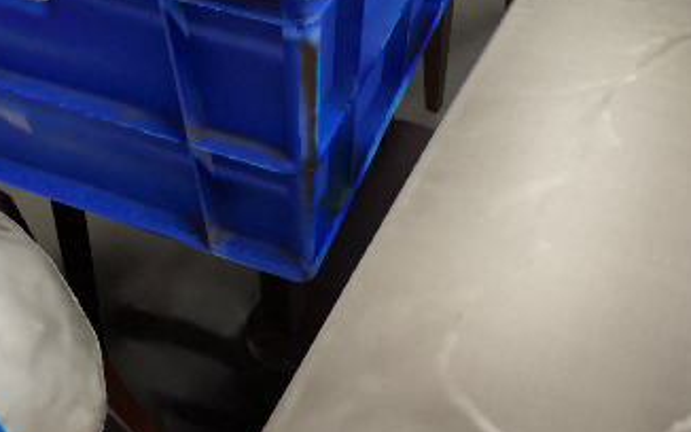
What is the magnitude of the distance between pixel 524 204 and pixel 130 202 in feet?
1.02

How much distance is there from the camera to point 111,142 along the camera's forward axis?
45.8 cm

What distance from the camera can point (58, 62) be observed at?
414 mm

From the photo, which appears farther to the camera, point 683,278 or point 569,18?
point 569,18

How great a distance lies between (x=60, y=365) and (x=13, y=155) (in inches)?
6.96

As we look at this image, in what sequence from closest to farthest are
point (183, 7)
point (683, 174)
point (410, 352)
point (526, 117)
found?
point (410, 352)
point (683, 174)
point (526, 117)
point (183, 7)

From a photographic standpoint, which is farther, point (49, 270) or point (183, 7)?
point (49, 270)

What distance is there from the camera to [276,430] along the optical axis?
20.6cm

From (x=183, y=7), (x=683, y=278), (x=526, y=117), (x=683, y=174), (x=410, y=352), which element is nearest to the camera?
(x=410, y=352)

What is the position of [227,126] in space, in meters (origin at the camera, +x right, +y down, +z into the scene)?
(-0.067, -0.051, 0.403)

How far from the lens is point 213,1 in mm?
316

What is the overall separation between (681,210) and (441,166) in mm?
87

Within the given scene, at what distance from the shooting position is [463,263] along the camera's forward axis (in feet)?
0.81

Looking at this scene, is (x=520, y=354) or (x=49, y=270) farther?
(x=49, y=270)

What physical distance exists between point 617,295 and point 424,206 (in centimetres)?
7.2

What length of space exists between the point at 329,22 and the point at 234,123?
0.08m

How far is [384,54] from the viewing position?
55.6 centimetres

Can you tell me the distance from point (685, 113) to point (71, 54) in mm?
319

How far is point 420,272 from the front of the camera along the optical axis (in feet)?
0.80

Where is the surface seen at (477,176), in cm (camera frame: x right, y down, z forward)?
(5.0, -1.5, 27.5)

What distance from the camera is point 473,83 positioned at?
313mm

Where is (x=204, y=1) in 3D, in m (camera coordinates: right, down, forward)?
(-0.063, -0.096, 0.317)

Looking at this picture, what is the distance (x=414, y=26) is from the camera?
62.6 cm
